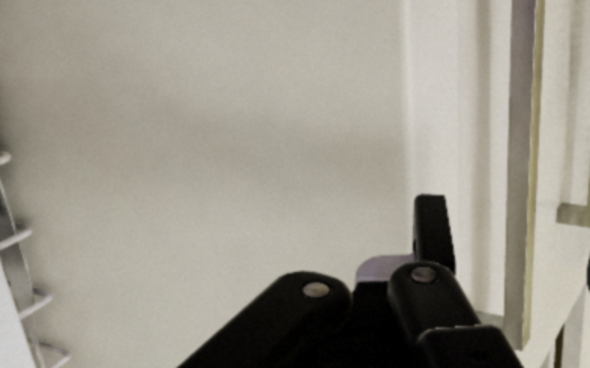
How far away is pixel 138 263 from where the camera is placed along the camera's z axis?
0.32 meters

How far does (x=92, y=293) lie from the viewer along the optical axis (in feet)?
1.14

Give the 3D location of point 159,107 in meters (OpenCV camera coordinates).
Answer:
(-0.049, -0.028, 0.279)

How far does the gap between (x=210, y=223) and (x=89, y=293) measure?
9.7 centimetres

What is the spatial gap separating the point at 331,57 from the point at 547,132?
255 millimetres

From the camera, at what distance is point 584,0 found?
47.2cm

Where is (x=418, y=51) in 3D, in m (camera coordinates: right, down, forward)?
(0.037, -0.039, 0.217)

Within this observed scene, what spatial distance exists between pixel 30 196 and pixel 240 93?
0.14 meters

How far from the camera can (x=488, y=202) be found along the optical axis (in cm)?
37.4

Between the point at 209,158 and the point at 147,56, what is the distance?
0.04 m

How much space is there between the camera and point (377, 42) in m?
0.22

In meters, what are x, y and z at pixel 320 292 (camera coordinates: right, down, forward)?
(0.004, 0.018, 0.117)

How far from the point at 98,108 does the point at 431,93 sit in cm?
13.8

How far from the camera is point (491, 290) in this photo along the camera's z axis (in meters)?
0.40

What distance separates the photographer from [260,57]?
24.4 cm

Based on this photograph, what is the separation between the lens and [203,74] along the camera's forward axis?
26.1 cm

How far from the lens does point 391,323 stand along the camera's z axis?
11.9cm
